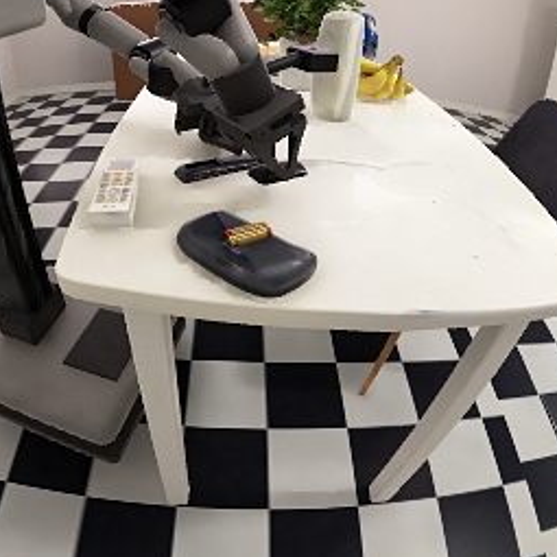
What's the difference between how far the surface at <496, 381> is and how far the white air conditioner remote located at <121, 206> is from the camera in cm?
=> With the white air conditioner remote located at <121, 206> set to zero depth, the surface at <496, 381> sits at 84.2 cm.
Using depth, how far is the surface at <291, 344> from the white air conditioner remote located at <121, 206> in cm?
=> The direct distance between the surface at <291, 344> and the white air conditioner remote located at <121, 206> works out to 95.0 cm.
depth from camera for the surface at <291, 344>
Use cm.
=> The depth of the surface at <291, 344> is 129.8 cm.
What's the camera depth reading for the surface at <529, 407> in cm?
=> In this image, the depth of the surface at <529, 407> is roughly 118.0 cm.
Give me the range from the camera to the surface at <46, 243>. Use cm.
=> In camera coordinates, the surface at <46, 243> has a depth of 154.7 cm.
